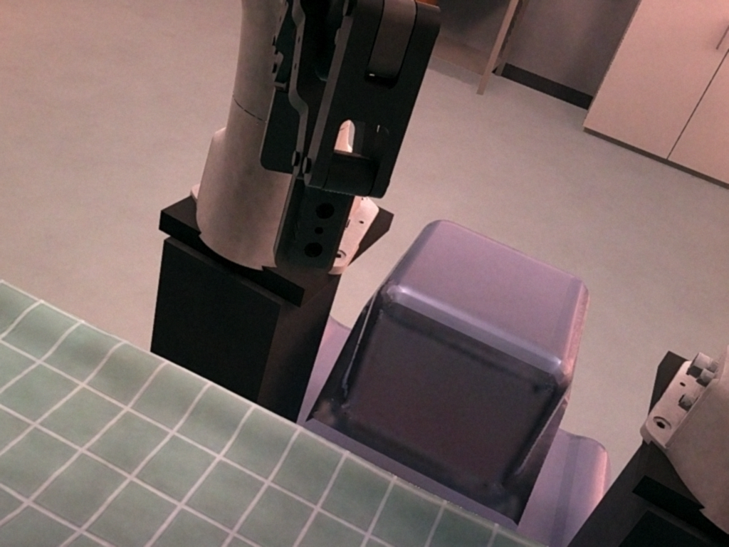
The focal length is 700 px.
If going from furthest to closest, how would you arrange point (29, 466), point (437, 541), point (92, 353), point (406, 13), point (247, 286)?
point (247, 286)
point (92, 353)
point (437, 541)
point (29, 466)
point (406, 13)

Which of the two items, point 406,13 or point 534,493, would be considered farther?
point 534,493

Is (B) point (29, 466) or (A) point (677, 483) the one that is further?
(A) point (677, 483)

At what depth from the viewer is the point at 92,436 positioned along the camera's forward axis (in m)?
0.485

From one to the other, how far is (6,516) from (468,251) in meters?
0.507

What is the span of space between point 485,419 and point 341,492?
23.5cm

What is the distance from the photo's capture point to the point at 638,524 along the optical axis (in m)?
0.580

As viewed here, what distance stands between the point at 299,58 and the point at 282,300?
1.486 ft

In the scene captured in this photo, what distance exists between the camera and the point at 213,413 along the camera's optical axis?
0.521 meters

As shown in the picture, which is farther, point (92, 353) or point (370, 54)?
point (92, 353)

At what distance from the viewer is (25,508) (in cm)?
43.0

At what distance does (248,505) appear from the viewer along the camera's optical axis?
1.554ft

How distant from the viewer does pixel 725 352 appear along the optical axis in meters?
0.642

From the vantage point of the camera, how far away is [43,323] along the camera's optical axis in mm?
548

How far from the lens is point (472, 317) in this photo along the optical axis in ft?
2.196

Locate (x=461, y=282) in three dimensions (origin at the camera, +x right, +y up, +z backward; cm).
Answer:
(9.9, -0.9, -71.3)

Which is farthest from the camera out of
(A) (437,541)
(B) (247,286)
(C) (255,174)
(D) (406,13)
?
(B) (247,286)

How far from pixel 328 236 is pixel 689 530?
18.74 inches

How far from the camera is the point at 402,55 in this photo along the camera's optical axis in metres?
0.193

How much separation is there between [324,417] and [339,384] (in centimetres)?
3.9

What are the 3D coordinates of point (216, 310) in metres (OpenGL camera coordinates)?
(-0.149, -0.037, -0.701)

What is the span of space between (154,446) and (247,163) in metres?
0.260

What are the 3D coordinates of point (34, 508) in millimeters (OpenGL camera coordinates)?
(-204, -145, -432)
